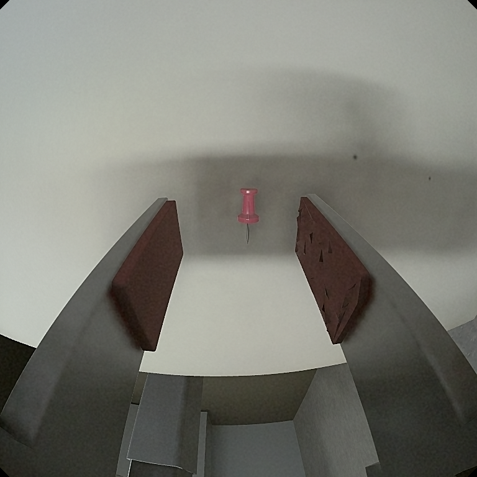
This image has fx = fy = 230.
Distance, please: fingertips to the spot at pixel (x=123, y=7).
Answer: My estimate: 113 millimetres.
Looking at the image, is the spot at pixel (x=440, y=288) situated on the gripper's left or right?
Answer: Confirmed: right.
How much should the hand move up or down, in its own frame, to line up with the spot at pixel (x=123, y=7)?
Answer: The up/down move of the end effector in its own frame that lines it up with the spot at pixel (x=123, y=7) is 98 millimetres up.
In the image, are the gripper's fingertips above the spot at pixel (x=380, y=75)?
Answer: No.
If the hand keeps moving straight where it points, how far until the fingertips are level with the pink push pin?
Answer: 14 millimetres.
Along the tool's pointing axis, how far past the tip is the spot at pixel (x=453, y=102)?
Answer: Roughly 26 millimetres.
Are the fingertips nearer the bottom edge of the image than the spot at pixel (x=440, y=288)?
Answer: No.
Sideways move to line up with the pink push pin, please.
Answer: Estimate: 5 millimetres right.
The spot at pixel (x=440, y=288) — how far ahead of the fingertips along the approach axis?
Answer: 13 millimetres more.
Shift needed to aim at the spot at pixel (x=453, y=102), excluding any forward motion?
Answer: 123 millimetres right and 67 millimetres up to line up with the spot at pixel (x=453, y=102).
